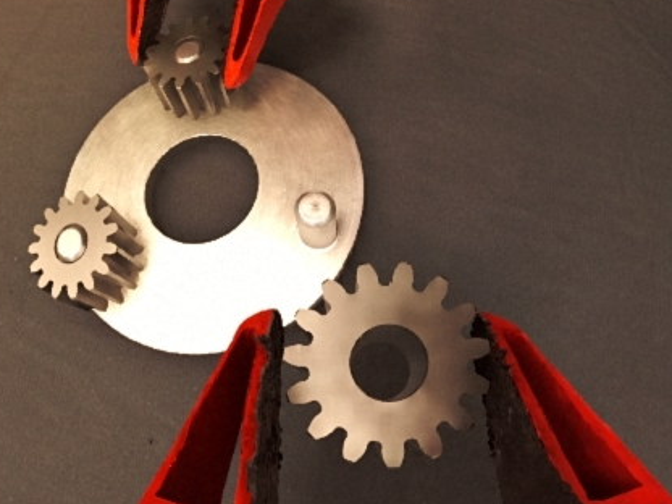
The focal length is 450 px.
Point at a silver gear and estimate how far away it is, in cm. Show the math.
Location: (403, 327)
Opposite edges: (297, 369), (468, 363)
Apparent size = √((468 − 297)² + (369 − 363)²) = 171 px
Physical size ≈ 3.5 cm
Depth = focal length × physical size ÷ apparent size = 450 × 3.5 ÷ 171 = 9.2 cm
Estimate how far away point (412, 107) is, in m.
0.210
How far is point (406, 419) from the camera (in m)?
0.081
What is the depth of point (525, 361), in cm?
8.8
